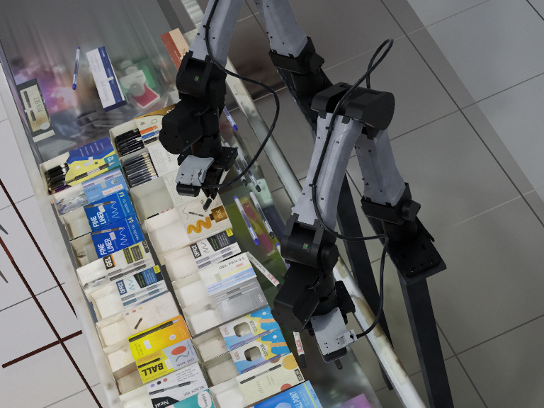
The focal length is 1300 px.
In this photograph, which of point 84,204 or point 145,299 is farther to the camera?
point 84,204

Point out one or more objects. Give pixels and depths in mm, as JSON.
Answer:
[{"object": "blue pen display box", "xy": [89, 253], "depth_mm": 2586}]

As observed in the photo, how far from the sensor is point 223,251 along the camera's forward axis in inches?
97.55

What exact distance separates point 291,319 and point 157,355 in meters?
0.382

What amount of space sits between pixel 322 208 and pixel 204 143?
0.441m

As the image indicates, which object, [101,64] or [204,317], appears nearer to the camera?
[204,317]

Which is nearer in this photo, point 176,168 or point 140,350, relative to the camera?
point 140,350

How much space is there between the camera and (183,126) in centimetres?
233.6

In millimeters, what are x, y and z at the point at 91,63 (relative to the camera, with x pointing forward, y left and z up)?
(2949, 410, 320)

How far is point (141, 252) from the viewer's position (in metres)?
2.523

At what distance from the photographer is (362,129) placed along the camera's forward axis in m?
2.143

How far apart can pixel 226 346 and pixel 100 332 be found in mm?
263

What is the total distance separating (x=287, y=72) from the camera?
9.069ft

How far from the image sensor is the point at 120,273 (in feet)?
8.198

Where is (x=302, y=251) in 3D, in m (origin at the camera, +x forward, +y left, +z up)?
(2.044, -0.049, -0.074)

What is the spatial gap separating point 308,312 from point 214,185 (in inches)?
16.54

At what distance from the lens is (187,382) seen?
229.8 centimetres

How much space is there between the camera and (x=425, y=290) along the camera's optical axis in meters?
2.527
